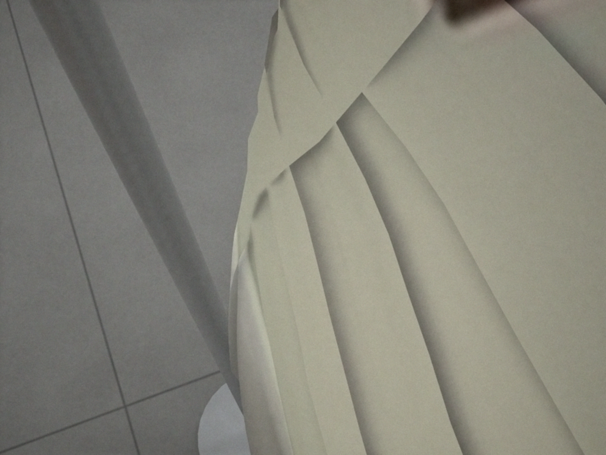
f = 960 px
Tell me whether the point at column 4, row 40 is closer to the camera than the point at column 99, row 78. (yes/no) No.
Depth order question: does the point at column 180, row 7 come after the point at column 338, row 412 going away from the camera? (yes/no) Yes.
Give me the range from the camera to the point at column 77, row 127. About 1168 mm.
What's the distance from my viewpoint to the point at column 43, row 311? About 1074 mm.
